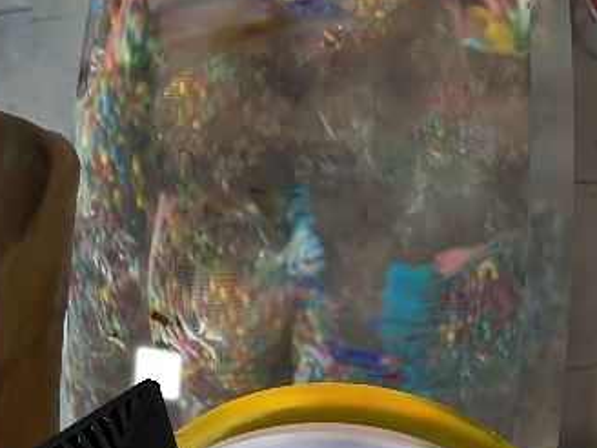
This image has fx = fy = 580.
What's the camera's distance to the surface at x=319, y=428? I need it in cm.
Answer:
15.4 centimeters
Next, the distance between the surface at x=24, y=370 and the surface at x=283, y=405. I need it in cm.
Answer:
8.3 centimeters
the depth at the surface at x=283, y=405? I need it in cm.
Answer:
17.1 centimeters
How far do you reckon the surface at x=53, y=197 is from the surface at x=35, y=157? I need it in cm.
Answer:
1.7 centimeters
